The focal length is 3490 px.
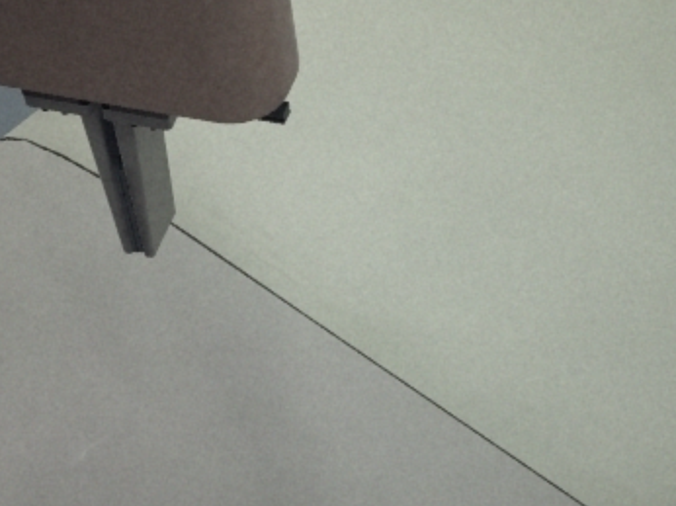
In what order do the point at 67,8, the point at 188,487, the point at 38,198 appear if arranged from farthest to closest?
the point at 38,198 → the point at 188,487 → the point at 67,8

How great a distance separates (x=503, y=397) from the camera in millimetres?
1534

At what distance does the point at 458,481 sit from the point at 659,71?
27.6 centimetres

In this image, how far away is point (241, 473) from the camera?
1.493m

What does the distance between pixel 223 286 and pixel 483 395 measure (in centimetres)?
12.8

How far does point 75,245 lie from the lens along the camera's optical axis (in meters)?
1.571

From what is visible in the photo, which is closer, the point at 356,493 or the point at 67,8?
the point at 67,8

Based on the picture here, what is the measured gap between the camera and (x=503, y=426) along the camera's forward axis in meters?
1.523

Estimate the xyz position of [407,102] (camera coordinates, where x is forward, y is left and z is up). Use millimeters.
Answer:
(1648, -33, 71)

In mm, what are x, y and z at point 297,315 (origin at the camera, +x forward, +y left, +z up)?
(1554, 18, -28)

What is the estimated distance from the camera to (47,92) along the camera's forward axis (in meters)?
1.298

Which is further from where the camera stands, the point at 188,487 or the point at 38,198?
the point at 38,198

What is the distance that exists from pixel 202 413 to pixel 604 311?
19.3cm

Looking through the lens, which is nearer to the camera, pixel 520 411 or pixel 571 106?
pixel 520 411

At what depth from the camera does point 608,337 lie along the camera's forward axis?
5.124 ft

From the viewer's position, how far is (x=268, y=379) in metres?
1.528

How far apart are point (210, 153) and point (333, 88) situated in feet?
0.240

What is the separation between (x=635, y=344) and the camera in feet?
5.118

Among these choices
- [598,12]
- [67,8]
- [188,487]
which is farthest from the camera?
[598,12]

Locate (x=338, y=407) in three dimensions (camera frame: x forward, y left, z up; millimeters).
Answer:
(1521, 0, -67)

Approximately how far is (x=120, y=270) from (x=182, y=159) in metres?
0.076

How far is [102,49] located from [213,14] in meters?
0.055

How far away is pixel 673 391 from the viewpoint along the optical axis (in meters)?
1.544
